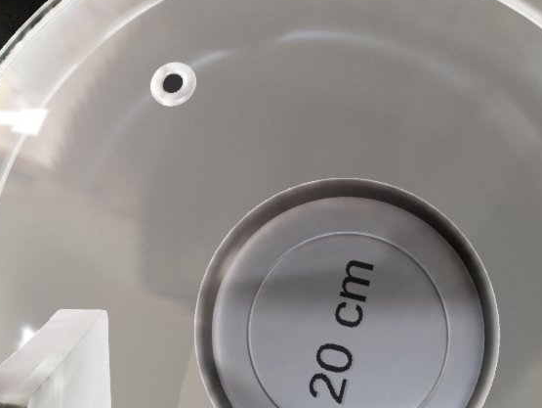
### farther from camera: the spot at 315,248 or the spot at 31,26?
[A] the spot at 31,26
[B] the spot at 315,248
A

### Depth reading at the spot at 248,384?
[A] 8 inches
[B] 1 inch
[C] 5 inches
[D] 3 inches
C

### Depth reading at the spot at 214,279?
[A] 3 inches
[B] 5 inches
B

